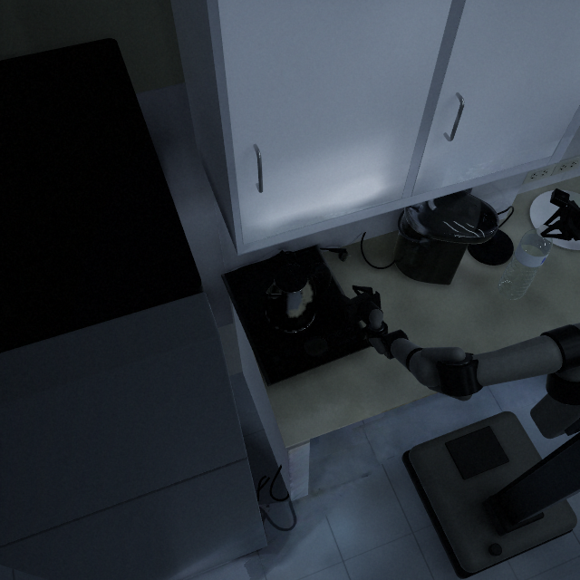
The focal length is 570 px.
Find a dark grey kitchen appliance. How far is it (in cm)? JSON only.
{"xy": [424, 252], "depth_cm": 180.0}
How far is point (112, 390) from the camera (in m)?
0.772
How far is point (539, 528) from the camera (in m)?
2.062
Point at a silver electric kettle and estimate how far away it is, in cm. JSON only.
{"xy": [289, 304], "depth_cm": 164.1}
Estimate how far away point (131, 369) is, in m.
0.745
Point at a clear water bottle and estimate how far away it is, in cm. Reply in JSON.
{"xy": [513, 277], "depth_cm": 179.9}
